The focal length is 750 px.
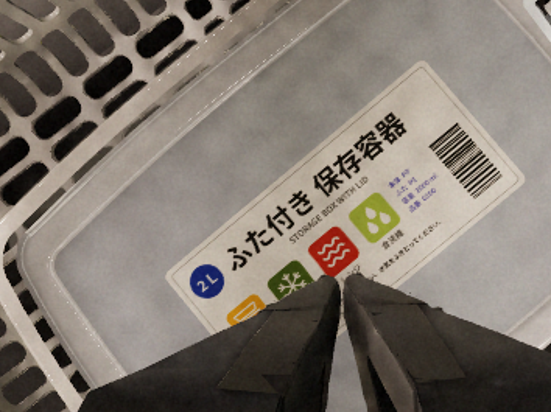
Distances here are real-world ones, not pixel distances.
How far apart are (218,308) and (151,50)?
0.150m

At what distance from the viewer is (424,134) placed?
9.56 inches

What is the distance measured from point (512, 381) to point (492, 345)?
0.015m

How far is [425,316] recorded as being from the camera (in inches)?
5.06

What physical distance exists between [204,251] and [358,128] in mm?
65

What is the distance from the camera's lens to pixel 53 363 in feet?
0.797

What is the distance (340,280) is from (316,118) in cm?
5.4

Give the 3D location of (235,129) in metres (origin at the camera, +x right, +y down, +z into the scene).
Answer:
(-0.013, -0.025, 0.248)

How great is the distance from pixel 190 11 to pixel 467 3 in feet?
0.487

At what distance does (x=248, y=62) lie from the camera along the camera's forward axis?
0.249 m

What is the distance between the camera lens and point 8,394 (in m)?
0.356

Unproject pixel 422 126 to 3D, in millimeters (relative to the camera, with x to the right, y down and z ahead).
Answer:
(48, -26, 243)

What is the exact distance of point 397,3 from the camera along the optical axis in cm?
24.3

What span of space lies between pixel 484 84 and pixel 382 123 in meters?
0.036

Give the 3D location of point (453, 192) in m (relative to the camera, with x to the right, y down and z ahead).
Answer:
(0.059, -0.005, 0.242)

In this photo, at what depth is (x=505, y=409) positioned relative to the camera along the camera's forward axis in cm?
9.0

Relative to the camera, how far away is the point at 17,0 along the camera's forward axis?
353 millimetres

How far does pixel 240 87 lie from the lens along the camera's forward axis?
24.8 cm
